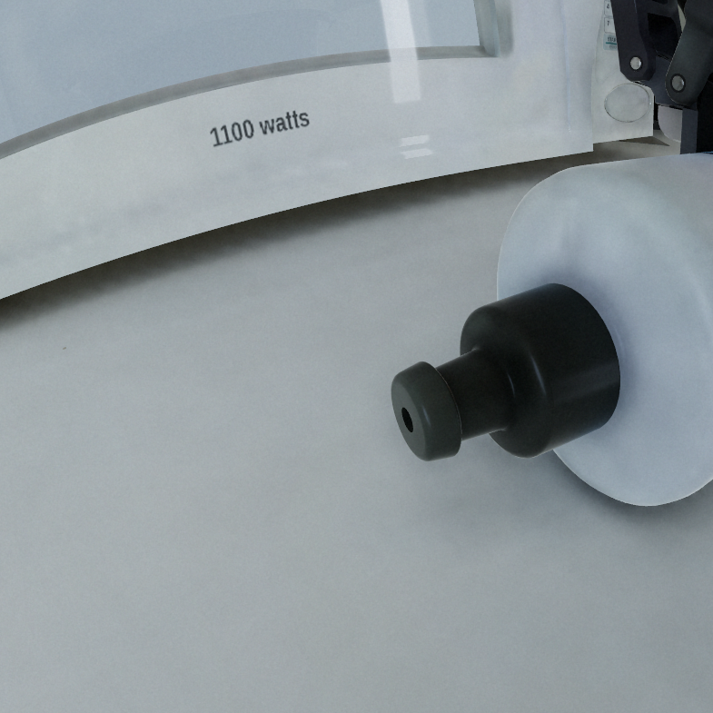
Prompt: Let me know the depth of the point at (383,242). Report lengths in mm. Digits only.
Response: 213

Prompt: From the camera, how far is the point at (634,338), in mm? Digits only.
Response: 68

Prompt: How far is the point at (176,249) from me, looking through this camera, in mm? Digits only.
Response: 246

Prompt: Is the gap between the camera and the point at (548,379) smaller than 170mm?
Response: Yes.

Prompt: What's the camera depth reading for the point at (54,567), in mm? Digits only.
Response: 85

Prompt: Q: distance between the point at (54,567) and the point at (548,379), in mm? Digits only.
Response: 101

